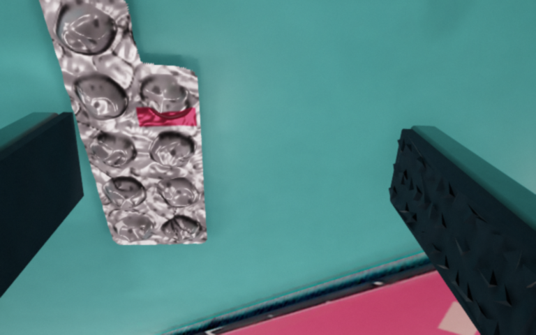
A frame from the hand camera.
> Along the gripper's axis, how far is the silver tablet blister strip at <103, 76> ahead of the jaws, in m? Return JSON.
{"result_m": 0.03}
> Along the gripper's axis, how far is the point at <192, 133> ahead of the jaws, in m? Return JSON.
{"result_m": 0.03}
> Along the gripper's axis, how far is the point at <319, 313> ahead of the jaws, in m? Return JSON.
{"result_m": 0.07}
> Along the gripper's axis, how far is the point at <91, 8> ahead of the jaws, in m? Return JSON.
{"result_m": 0.02}
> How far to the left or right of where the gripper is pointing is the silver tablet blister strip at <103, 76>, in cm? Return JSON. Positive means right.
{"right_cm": -4}
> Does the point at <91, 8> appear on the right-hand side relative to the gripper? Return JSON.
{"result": false}
